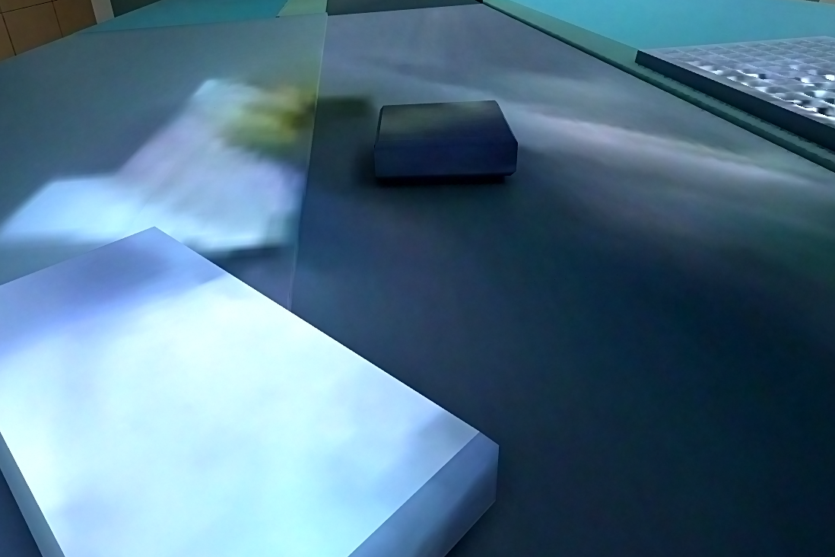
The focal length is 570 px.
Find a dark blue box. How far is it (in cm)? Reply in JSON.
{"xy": [434, 131], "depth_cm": 37.1}
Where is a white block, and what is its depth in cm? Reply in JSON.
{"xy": [328, 492], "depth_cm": 13.1}
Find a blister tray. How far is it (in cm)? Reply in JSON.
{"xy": [778, 79], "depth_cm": 46.4}
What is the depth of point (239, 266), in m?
0.28
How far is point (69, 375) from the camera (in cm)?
17.4
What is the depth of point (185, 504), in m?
0.13
